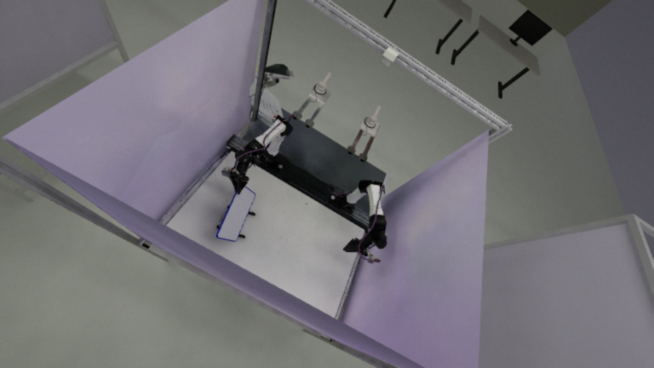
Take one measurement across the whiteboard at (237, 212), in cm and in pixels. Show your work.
Real size ≈ 30.0 cm
Edges: (225, 240), (248, 188)
Size in the image = √((248 − 225)² + (240 − 188)²) = 57 px
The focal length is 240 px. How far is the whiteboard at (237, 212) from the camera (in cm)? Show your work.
Depth = focal length × real size ÷ size in the image = 240 × 30.0 ÷ 57 = 126.3 cm
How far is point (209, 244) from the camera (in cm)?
135.1
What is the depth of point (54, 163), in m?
0.604
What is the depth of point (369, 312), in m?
1.242
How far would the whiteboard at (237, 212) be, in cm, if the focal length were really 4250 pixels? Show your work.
Depth = focal length × real size ÷ size in the image = 4250 × 30.0 ÷ 57 = 2236.8 cm
